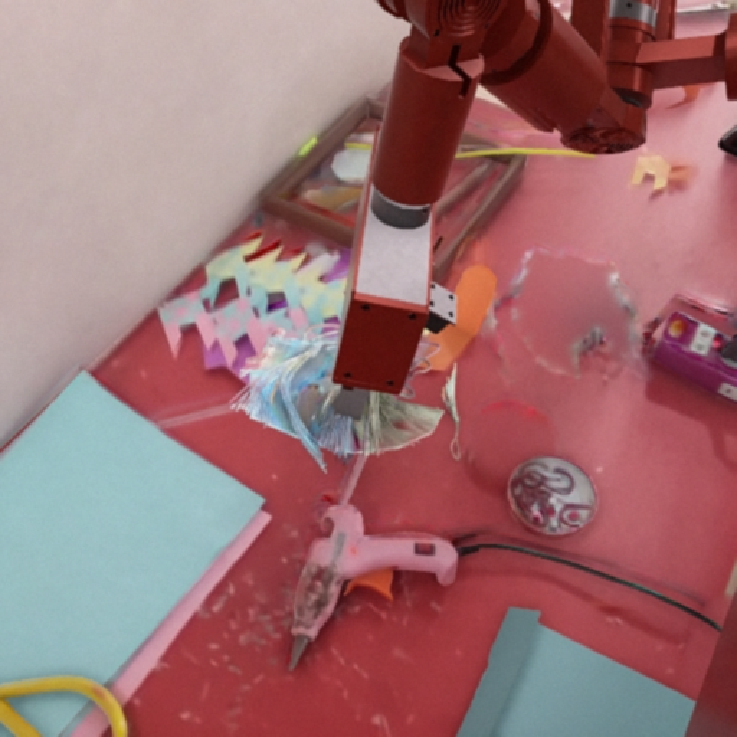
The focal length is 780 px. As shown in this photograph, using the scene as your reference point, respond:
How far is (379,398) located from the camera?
0.60 metres

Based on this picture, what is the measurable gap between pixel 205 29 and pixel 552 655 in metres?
0.59

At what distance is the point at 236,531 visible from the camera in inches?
24.71

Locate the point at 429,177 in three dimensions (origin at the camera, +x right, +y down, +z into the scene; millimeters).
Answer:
(33, -103, 420)

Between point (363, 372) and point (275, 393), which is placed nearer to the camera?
point (363, 372)

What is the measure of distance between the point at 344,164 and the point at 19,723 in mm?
649

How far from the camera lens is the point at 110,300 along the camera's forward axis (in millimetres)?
727

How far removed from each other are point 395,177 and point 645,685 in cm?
40.0

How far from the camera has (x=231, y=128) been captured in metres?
0.77

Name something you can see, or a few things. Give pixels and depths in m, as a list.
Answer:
- round pink dish (541, 503): 0.644 m
- tassels (279, 403): 0.585 m
- pink sheet (123, 691): 0.557 m
- woven paper braid (213, 324): 0.767 m
- pink glue gun (376, 559): 0.593 m

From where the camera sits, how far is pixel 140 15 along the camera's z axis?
613mm

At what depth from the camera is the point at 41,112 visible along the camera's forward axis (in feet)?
1.88

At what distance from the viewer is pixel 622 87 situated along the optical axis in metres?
0.56

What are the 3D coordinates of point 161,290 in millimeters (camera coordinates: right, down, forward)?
(-209, -80, 789)

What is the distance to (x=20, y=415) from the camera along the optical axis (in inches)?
27.16

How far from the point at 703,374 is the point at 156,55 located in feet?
1.81

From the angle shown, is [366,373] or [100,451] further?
[100,451]

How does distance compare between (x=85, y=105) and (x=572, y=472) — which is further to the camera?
(x=572, y=472)
